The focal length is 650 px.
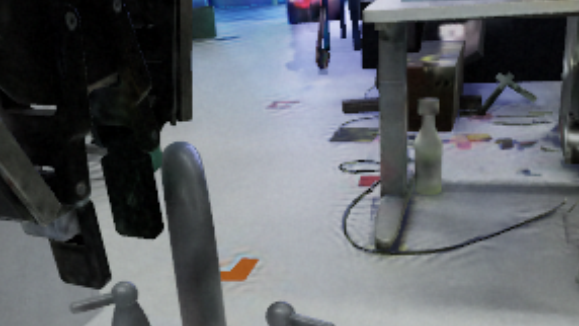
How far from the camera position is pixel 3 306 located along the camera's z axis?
386 mm

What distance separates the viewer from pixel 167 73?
275 millimetres

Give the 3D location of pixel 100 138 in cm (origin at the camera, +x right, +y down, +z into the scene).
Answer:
(-7.9, -1.0, 26.8)

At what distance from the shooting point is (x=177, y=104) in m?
0.275

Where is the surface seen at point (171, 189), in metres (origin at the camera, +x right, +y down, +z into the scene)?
(-0.050, 0.011, 0.272)

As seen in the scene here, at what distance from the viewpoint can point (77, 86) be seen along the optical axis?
21.4cm

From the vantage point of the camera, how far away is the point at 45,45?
20.8 centimetres

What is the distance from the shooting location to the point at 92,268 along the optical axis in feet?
0.787

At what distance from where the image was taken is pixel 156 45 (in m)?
0.284

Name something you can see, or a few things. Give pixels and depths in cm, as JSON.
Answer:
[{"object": "sink faucet", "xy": [201, 262], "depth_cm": 26.2}, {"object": "bottle", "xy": [428, 158], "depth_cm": 189.1}, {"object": "faucet handle", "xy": [282, 322], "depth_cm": 34.2}]

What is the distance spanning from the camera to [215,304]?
268 millimetres
